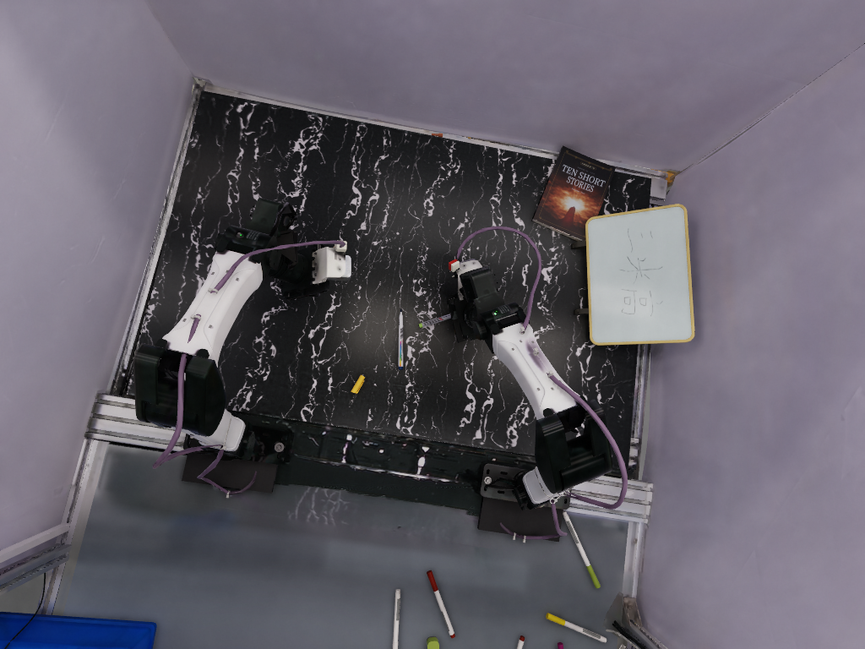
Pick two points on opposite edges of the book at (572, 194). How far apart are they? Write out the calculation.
Physical span: about 14.0 cm
Opposite edges: (546, 184), (601, 206)
Apparent span = sqrt((601 - 546)^2 + (206 - 184)^2) = 59 px
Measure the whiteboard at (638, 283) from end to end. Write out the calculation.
Physical span: about 30.1 cm
Opposite edges: (634, 210), (642, 343)
Apparent span = sqrt((642 - 634)^2 + (343 - 210)^2) = 133 px
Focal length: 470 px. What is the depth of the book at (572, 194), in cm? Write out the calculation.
Depth = focal length * physical span / apparent span = 470 * 14.0 / 59 = 111.5 cm
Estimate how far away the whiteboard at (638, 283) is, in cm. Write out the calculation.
Depth = focal length * physical span / apparent span = 470 * 30.1 / 133 = 106.4 cm
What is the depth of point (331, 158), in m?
1.10
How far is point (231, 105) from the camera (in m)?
1.09
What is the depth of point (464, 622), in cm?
99.7
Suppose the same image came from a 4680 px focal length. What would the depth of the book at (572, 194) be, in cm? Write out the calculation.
Depth = focal length * physical span / apparent span = 4680 * 14.0 / 59 = 1110.5 cm
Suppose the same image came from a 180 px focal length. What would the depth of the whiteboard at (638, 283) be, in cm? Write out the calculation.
Depth = focal length * physical span / apparent span = 180 * 30.1 / 133 = 40.7 cm
